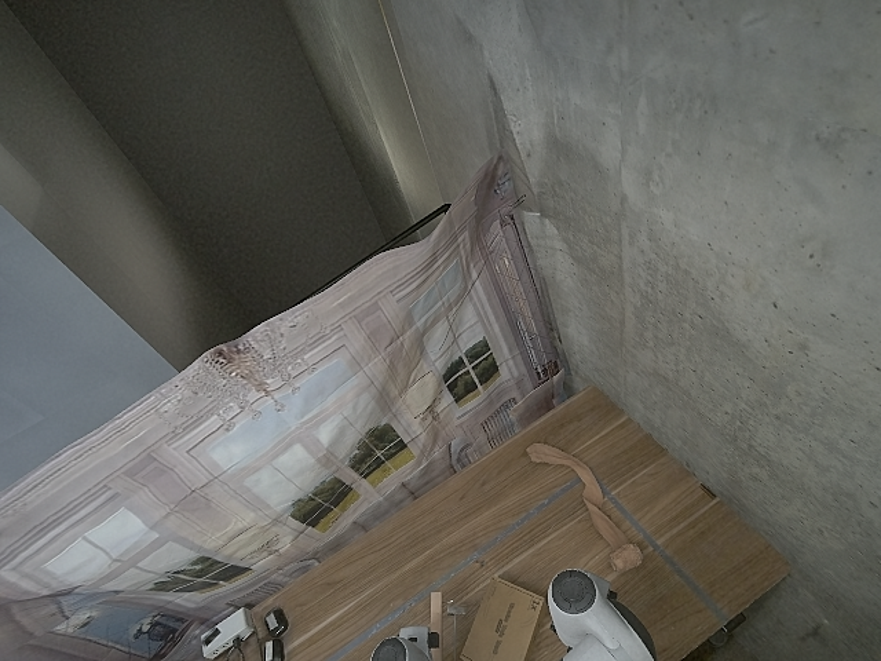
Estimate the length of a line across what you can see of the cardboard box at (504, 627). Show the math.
Real size ≈ 15.8 cm
Edge pixels: (476, 616), (536, 640)
Size in the image = √((536 - 476)² + (640 - 616)²) = 65 px
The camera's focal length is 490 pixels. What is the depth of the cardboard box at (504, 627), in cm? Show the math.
Depth = focal length · real size / size in the image = 490 · 15.8 / 65 = 119.1 cm
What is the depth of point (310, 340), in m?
1.04
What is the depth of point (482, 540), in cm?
145.3
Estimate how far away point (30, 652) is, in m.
1.14
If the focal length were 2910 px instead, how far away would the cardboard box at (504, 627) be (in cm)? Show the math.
Depth = focal length · real size / size in the image = 2910 · 15.8 / 65 = 707.4 cm
